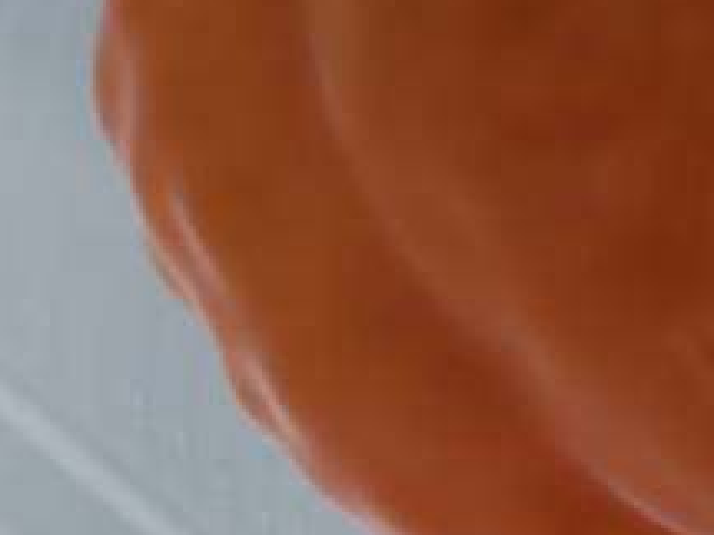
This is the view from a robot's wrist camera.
Depth reading at the spot at <410, 520>? Roughly 11.4 centimeters.
Guess how far the spot at <469, 68> is from the lens. Roughly 9.7 centimeters.
How far apart are the spot at <496, 21> and the spot at <469, 68> in real space, point to point? Roughly 0.2 centimeters.
Looking at this photo, what's the depth of the spot at <566, 526>? Roughly 11.1 centimeters.
Q: distance between the spot at <320, 380> and the spot at <410, 520>? Roughly 0.8 centimeters.
Could you work out the distance between the spot at <566, 526> and the spot at <376, 117>? Roughly 2.1 centimeters.
Tell me how far into the scene the spot at <320, 380> sits, measured from the camera. Roughly 11.1 centimeters.
Give the depth of the spot at <496, 21> relative to the camera. Roughly 9.6 centimeters.
